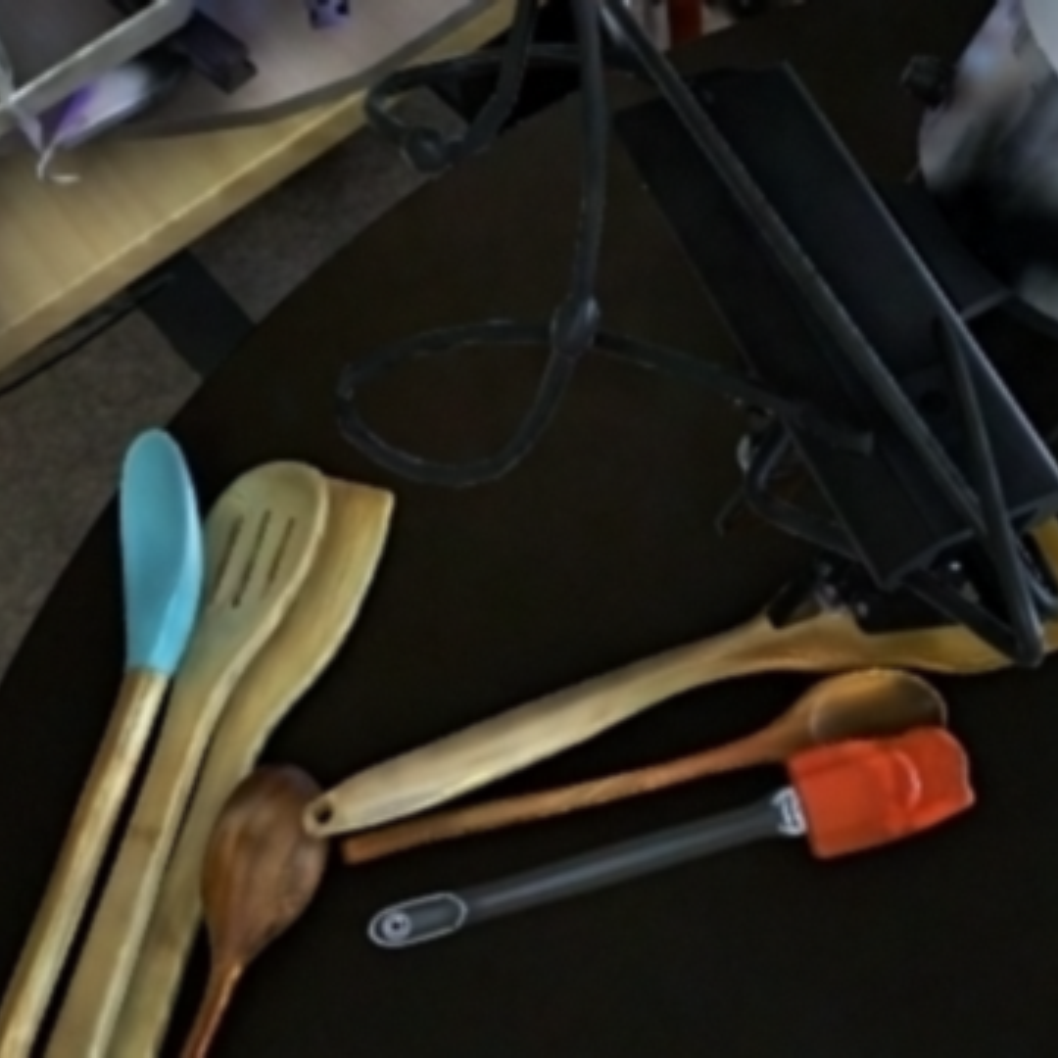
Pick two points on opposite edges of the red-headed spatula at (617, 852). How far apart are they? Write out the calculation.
True size ≈ 21.7 cm
Edges: (382, 911), (966, 765)
Apparent size = √((966 − 382)² + (911 − 765)²) = 602 px
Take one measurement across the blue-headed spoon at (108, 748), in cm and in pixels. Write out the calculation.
True size ≈ 21.0 cm
Edges: (48, 1001), (180, 453)
Apparent size = √((180 − 48)² + (1001 − 453)²) = 564 px
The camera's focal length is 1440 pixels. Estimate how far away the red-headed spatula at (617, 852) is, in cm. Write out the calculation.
Distance from the camera = focal length × true size ÷ apparent size = 1440 × 21.7 ÷ 602 = 51.9 cm
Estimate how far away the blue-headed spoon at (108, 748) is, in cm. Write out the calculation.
Distance from the camera = focal length × true size ÷ apparent size = 1440 × 21.0 ÷ 564 = 53.6 cm
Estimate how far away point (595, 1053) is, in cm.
49.8
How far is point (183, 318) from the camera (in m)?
1.503
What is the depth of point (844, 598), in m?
0.455
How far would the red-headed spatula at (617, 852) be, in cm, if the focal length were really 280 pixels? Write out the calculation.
Distance from the camera = focal length × true size ÷ apparent size = 280 × 21.7 ÷ 602 = 10.1 cm
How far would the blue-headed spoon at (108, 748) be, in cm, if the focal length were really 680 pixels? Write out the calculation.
Distance from the camera = focal length × true size ÷ apparent size = 680 × 21.0 ÷ 564 = 25.3 cm
